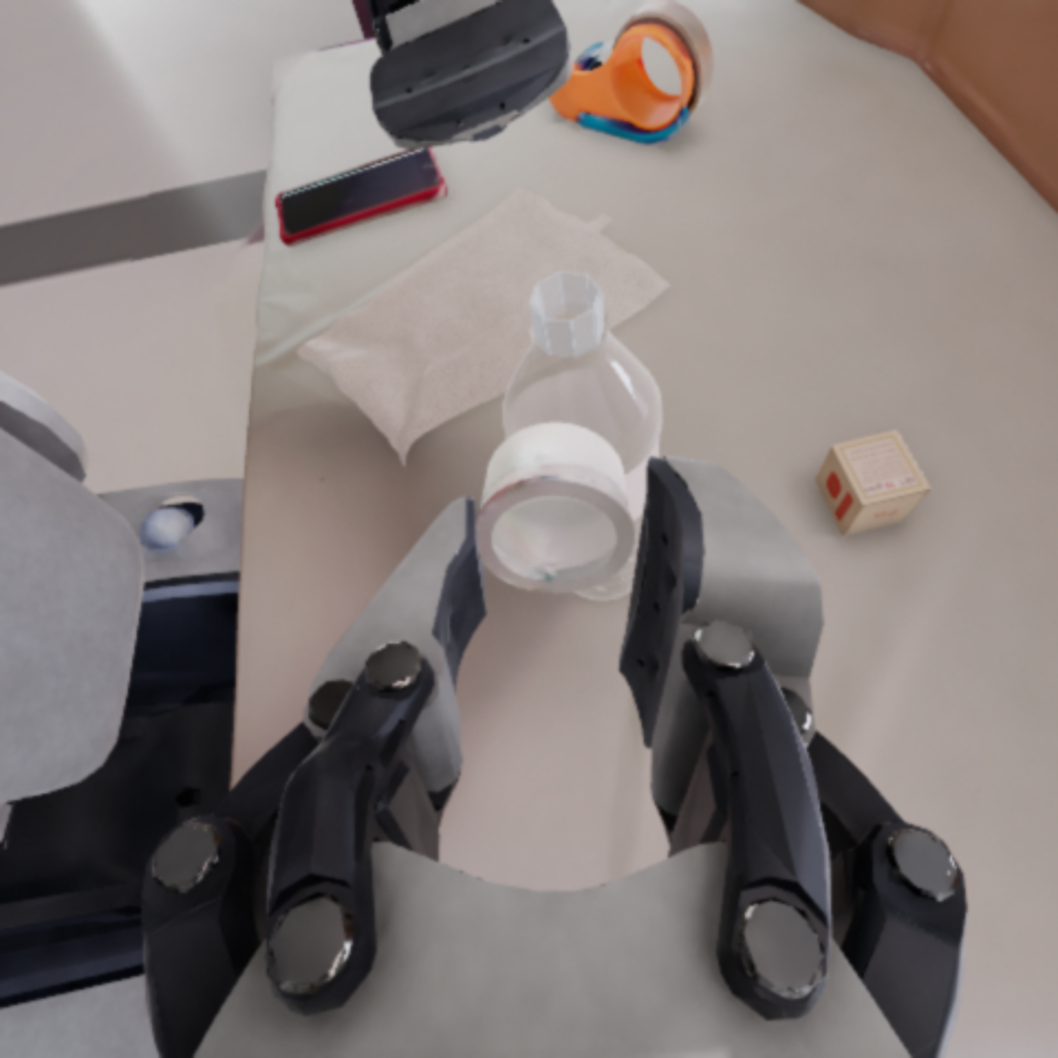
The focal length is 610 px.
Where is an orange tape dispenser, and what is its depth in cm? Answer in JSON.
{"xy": [620, 111], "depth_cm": 59.4}
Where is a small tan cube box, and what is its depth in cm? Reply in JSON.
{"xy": [876, 499], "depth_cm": 36.3}
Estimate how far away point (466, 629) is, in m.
0.12
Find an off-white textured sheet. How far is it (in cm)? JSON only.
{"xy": [422, 347], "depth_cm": 51.2}
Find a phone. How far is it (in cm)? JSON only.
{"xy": [314, 214], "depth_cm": 60.2}
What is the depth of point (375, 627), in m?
0.10
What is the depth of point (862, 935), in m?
0.07
